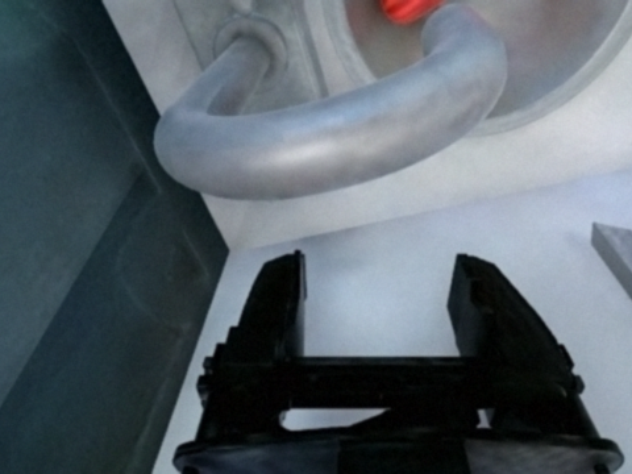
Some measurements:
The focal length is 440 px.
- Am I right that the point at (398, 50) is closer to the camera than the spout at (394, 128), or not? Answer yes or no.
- no
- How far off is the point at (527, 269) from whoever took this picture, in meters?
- Around 0.21 meters.
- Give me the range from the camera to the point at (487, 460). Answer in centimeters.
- The point at (487, 460) sits about 10 centimeters away.
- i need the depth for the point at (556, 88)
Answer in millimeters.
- Roughly 231 millimeters from the viewpoint.
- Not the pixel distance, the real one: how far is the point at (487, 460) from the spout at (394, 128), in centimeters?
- About 8 centimeters, straight-line.
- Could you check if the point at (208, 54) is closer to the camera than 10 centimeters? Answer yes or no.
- no
